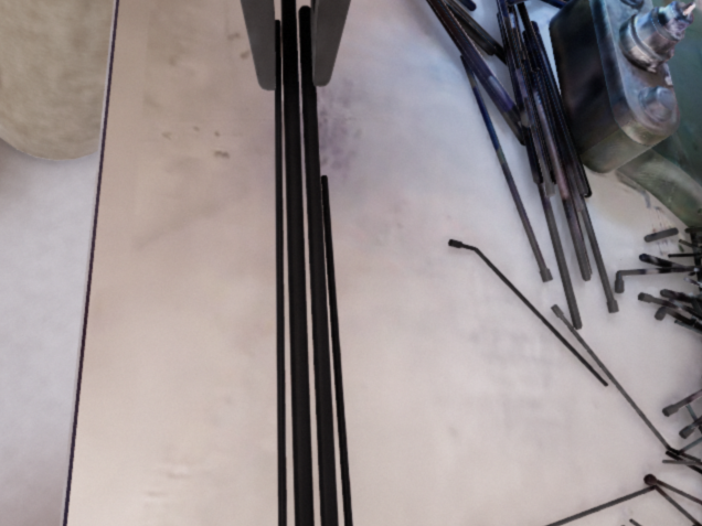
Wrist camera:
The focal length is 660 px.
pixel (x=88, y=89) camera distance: 79.4 cm
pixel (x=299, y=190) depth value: 14.7 cm
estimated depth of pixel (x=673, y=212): 33.1 cm
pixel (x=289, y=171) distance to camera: 14.8 cm
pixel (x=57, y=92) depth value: 77.9 cm
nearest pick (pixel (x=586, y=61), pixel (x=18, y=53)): pixel (x=586, y=61)
